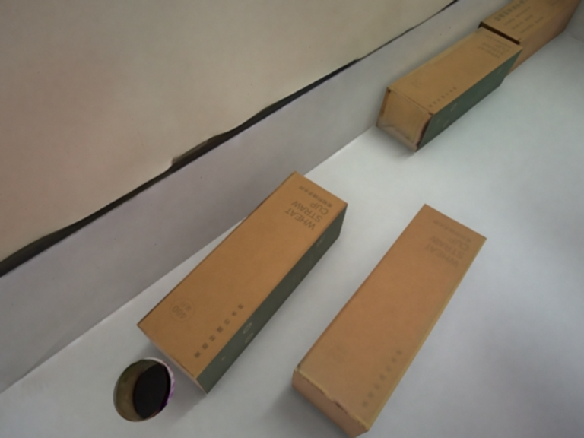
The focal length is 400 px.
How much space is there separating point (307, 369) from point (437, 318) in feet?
0.381

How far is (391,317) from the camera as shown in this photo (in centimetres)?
32.9

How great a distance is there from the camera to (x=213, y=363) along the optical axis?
31.2 cm

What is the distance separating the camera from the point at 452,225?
15.04 inches

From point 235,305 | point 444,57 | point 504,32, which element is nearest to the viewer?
point 235,305

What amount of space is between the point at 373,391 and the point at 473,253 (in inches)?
6.24

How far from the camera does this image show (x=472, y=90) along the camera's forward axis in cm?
51.1

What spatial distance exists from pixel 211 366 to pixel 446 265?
0.717 ft

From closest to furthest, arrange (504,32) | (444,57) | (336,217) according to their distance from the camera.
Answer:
(336,217)
(444,57)
(504,32)

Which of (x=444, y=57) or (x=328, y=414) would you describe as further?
(x=444, y=57)

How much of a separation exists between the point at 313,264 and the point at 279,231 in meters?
0.065

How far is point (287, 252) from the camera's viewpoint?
358 millimetres

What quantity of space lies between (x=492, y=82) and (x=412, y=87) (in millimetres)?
148

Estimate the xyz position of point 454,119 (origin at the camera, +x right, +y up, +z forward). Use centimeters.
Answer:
(22.0, 13.5, 54.3)

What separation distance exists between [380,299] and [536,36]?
1.658 feet

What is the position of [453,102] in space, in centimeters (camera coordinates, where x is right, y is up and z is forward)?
(19.7, 14.3, 48.8)

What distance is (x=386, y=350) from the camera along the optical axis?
314 millimetres

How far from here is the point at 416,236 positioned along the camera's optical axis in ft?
1.227

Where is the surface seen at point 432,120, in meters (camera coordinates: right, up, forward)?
(0.167, 0.118, 0.477)

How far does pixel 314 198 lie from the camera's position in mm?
393

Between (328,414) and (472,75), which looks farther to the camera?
(472,75)

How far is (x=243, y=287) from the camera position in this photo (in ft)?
1.109
